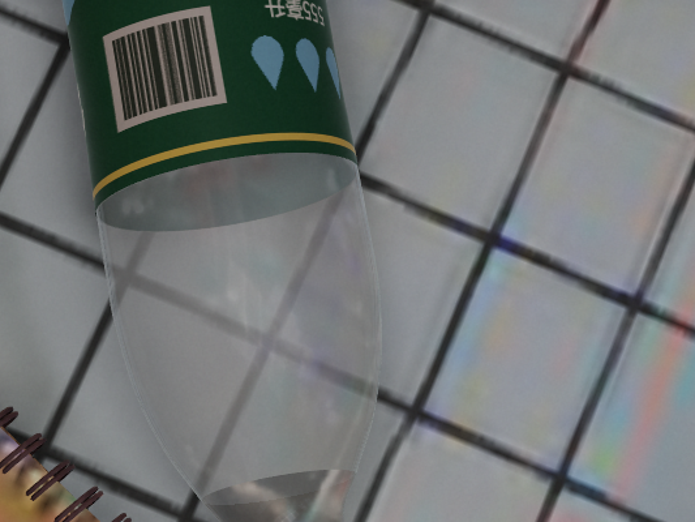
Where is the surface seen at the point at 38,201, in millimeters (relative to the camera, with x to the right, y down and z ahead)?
(-76, -15, 711)

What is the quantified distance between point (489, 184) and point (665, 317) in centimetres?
5.4

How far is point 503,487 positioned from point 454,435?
17 millimetres

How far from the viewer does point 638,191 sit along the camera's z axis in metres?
0.722

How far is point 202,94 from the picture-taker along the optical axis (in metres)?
0.655

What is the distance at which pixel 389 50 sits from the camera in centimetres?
72.7

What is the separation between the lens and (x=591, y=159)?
0.723 m

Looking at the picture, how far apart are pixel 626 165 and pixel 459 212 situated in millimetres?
44

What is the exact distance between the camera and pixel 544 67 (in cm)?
72.8

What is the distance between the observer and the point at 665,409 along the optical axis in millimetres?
710

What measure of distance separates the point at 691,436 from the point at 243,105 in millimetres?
143

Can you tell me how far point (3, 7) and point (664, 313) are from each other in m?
0.181

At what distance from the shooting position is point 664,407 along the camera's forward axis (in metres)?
0.710

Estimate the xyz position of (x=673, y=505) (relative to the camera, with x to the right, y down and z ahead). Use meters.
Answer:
(0.079, 0.059, 0.704)

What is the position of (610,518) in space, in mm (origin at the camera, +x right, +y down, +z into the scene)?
(64, 62, 703)

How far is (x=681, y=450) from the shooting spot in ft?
2.322

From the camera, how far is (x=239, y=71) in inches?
25.89

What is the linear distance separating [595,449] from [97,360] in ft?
0.403
